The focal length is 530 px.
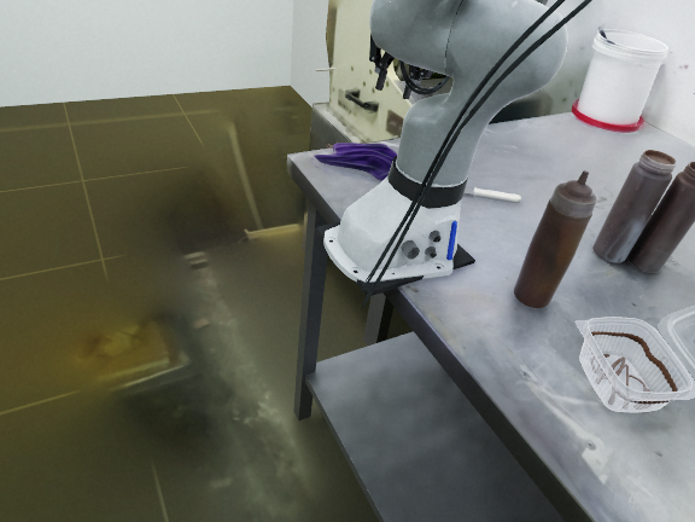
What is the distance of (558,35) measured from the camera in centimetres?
60.1

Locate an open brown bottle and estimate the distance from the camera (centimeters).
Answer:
[693, 199], 78.9 centimeters

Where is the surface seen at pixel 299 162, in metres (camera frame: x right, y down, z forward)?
(-0.093, -0.194, 1.047)

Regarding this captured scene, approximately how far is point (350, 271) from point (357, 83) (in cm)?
95.5

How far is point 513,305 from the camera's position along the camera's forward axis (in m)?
0.78

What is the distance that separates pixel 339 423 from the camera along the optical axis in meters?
1.35

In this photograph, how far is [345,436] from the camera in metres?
1.32

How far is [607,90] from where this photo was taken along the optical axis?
4.326 ft

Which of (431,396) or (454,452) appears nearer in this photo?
(454,452)

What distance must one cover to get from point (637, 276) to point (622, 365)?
0.767ft

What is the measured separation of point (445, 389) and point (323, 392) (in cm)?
34.0

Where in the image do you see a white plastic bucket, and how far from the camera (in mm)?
(624, 65), 1275 mm

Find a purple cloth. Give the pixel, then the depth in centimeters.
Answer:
(378, 162), 107.1 centimeters

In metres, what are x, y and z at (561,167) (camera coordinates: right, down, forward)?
(0.472, -0.206, 1.157)

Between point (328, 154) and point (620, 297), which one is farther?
point (328, 154)

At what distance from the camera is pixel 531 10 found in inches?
23.73

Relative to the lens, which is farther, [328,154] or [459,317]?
[328,154]

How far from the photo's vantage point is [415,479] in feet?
4.11

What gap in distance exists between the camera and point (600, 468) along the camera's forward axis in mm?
586

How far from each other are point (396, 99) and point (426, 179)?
0.84m
